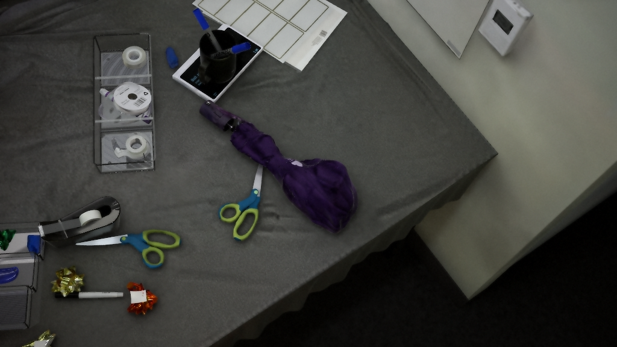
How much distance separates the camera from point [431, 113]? 5.5 feet.
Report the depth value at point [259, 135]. 5.0 feet.
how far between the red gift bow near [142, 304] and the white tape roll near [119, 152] 1.2 feet.
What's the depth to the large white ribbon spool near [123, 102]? 5.1 feet.
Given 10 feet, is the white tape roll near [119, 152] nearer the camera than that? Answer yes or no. Yes.
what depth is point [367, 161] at 5.3 feet.
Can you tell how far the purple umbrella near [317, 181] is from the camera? 4.9 feet.
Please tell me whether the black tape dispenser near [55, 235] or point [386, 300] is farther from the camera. Point [386, 300].
